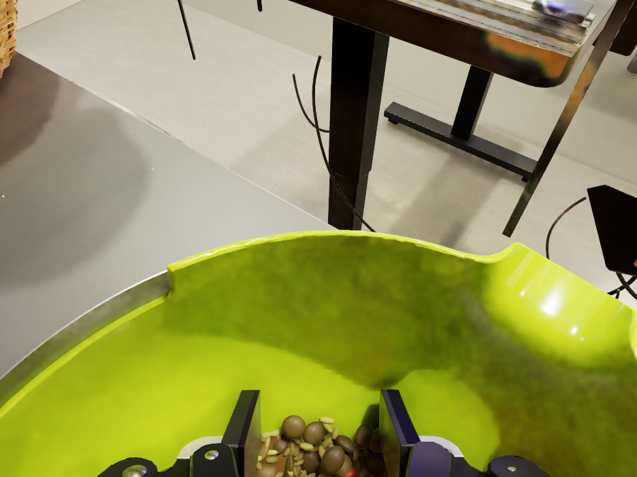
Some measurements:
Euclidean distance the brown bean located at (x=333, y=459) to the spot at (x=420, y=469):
5 cm
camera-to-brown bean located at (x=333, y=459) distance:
15 cm
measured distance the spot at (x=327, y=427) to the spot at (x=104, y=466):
8 cm
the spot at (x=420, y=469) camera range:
11 cm
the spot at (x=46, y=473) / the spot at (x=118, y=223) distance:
15 cm
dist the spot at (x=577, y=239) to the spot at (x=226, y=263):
143 cm
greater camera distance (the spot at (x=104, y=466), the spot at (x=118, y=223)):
The spot at (x=118, y=223)
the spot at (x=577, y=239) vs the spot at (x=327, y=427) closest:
The spot at (x=327, y=427)
